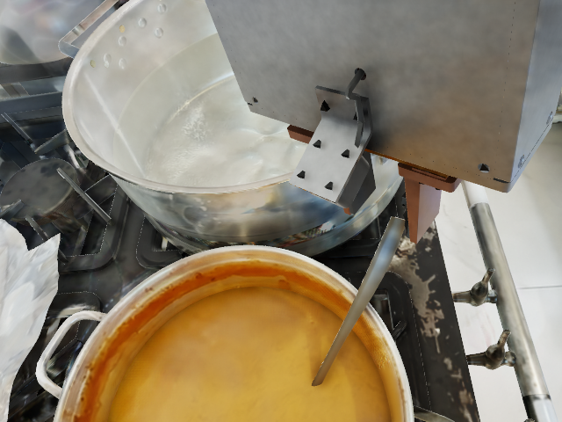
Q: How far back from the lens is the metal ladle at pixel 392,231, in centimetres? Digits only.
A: 30.6
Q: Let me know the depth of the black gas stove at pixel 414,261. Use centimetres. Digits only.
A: 50.0
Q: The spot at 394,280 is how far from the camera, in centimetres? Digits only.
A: 48.4
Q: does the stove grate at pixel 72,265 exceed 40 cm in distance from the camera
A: Yep.
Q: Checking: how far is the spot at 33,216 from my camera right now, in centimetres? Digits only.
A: 64.5
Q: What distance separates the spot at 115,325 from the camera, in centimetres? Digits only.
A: 37.3
